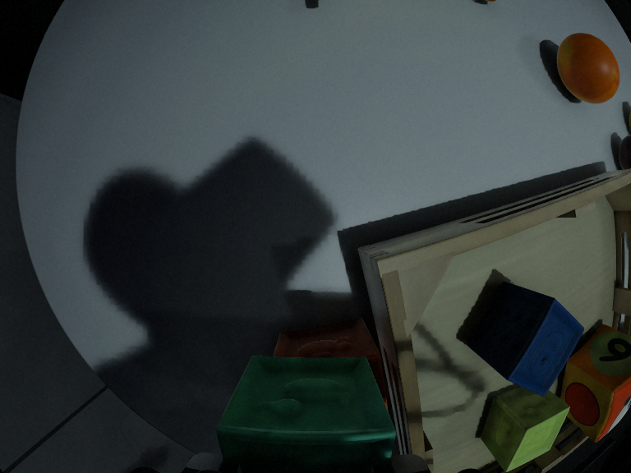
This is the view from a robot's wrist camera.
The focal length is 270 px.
the lime green block near (519,418) depth from viewpoint ... 0.131 meters.
estimated 3D distance, the lime green block near (519,418) to the surface at (348,68) ... 0.289 meters.
sensor-to-orange near (568,71) distance ... 0.132 meters.
